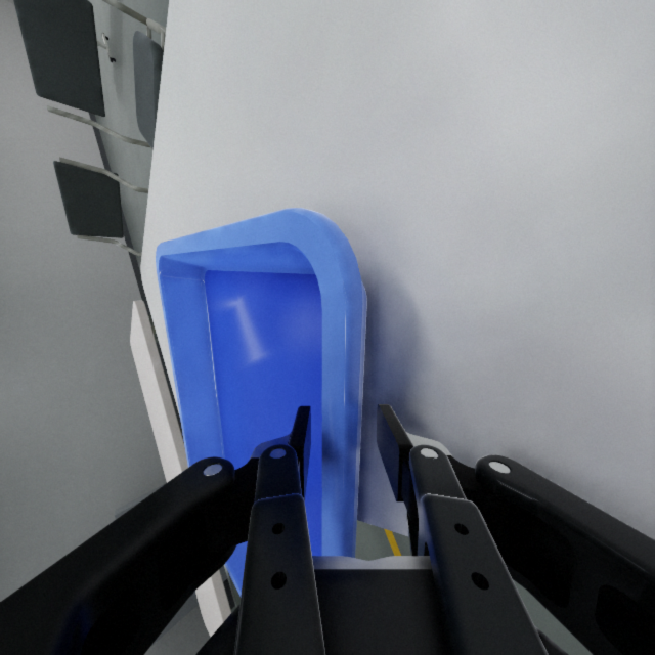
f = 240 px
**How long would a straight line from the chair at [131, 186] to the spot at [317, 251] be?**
196.2 cm

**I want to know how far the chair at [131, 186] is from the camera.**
144.0 cm

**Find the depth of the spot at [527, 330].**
8.6 cm

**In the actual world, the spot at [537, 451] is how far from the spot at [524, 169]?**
9.9 cm

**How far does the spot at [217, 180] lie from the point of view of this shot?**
23.2 cm

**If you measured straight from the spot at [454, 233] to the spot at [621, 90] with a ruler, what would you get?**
4.9 cm

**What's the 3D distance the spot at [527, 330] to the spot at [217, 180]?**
27.0 cm

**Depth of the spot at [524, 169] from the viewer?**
7.9 cm

